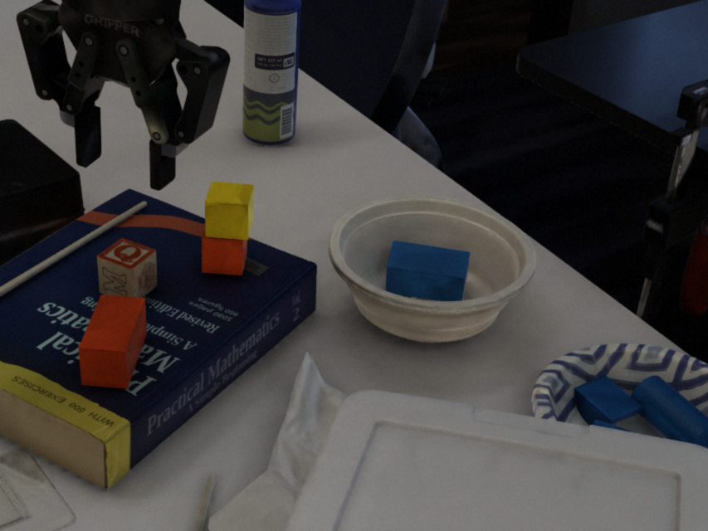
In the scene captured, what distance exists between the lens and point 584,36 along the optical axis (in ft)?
3.42

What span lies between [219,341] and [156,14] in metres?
0.22

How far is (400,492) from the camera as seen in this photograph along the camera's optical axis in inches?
23.30

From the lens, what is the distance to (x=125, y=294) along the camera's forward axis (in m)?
0.84

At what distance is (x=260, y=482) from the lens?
729 millimetres

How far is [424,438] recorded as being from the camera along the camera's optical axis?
0.62m

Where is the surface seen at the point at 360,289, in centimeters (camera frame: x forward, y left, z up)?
(85.3, -0.5, -1.7)

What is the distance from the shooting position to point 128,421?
2.431ft

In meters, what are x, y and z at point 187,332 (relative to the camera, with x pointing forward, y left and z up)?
(0.821, 0.112, -0.045)

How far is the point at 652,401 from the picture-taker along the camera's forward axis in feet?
2.67

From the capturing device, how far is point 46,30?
760 millimetres

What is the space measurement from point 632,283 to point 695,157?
1.51 meters

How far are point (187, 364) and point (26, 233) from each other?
22.2 cm

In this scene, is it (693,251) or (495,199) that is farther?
(495,199)

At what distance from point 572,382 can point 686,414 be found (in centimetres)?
8.0

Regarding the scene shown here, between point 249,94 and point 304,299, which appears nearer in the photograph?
point 304,299

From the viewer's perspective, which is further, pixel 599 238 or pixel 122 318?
pixel 599 238
